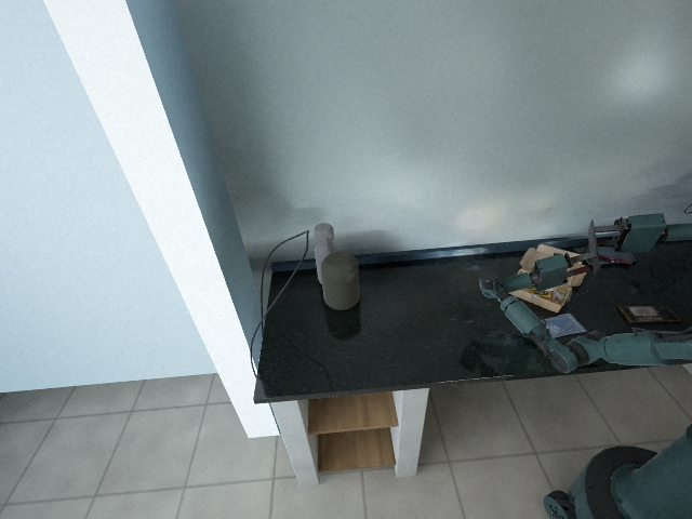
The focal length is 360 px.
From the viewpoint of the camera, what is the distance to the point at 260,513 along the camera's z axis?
1.508m

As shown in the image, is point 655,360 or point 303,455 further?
point 303,455

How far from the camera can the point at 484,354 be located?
43.31 inches

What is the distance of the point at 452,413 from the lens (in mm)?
1801

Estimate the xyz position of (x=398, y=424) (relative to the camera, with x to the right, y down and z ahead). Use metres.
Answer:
(0.196, 0.617, 1.332)

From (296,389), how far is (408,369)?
337mm

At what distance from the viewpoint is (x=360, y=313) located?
1.266m

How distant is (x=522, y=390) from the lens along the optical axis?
1.876 metres

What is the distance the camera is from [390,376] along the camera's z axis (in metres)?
1.057

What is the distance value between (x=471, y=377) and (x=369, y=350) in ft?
1.028

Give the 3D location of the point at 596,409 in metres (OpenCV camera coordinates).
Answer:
(1.248, 0.747, 1.776)

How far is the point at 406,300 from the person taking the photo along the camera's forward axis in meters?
1.304

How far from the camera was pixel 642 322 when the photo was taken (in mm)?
1156

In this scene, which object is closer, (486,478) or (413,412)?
(413,412)

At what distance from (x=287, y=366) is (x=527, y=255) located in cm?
101.5

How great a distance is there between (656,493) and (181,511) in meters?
1.763

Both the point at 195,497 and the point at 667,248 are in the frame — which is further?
the point at 195,497
